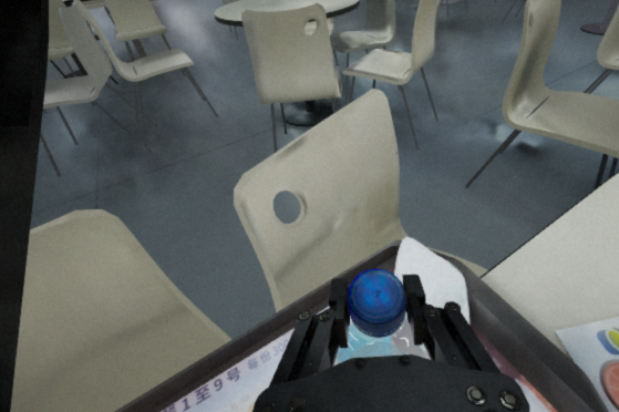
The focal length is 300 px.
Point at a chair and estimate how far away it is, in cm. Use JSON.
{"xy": [604, 119], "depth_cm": 121.3}
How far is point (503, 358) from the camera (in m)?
0.314
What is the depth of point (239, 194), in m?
0.375
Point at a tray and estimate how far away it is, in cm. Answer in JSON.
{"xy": [569, 384], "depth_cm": 28.1}
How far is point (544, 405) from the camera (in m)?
0.282
